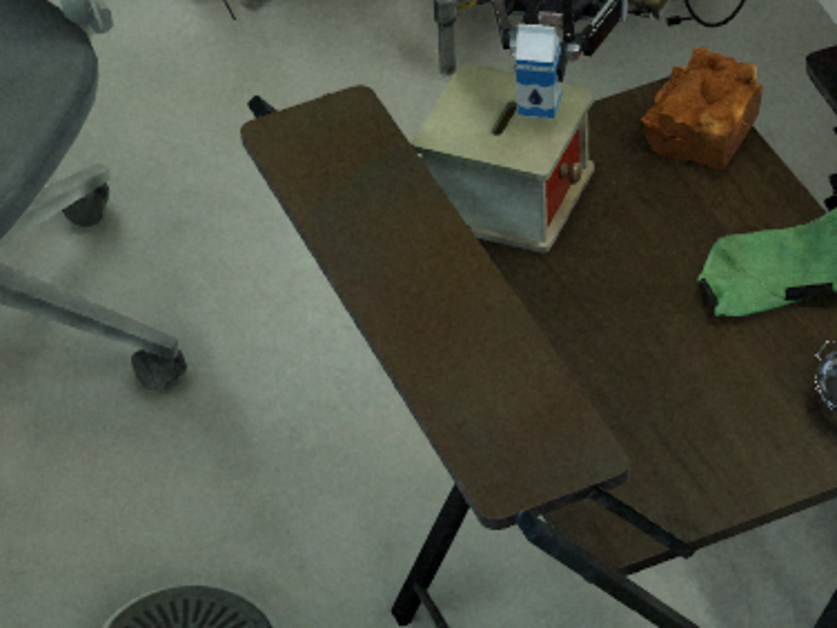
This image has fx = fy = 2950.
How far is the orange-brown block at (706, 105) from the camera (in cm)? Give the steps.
Actual size ≈ 12.3 cm
Endpoints: (675, 157), (735, 60)
Size in the image = √((735 - 675)² + (157 - 60)²) = 114 px
Depth = focal length × actual size / size in the image = 2950 × 12.3 / 114 = 318.3 cm
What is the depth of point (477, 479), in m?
2.69
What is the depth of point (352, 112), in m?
3.08
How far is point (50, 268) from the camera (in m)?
4.18
